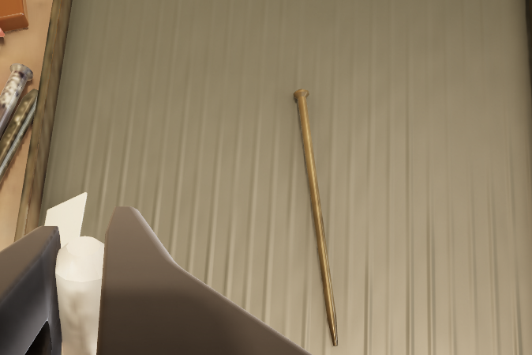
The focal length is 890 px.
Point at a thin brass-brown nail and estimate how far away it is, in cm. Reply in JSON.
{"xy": [333, 323], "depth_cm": 24.5}
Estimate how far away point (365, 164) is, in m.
0.264
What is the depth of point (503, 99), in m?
0.267
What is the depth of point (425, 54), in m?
0.275
